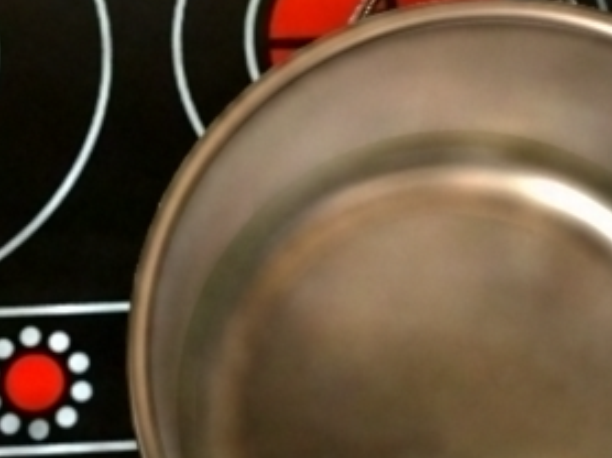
Does the surface at (194, 181) appear closer to the camera than the surface at (399, 148) in this picture?

Yes

What's the distance from my viewpoint to the silver pot at pixel (608, 223), in m? Tell me briefly.

0.264 meters from the camera.

Tell me the distance from the viewpoint to the surface at (25, 9). Give it in m. Tell me briefly.

Approximately 0.276 meters.

what depth is the surface at (298, 368) at
Give it in m. Tell me briefly.

It's roughly 0.253 meters from the lens.

How far from the silver pot at pixel (608, 223) is the surface at (357, 366), in m? Tell me briefly.

Around 0.058 meters, point to point.

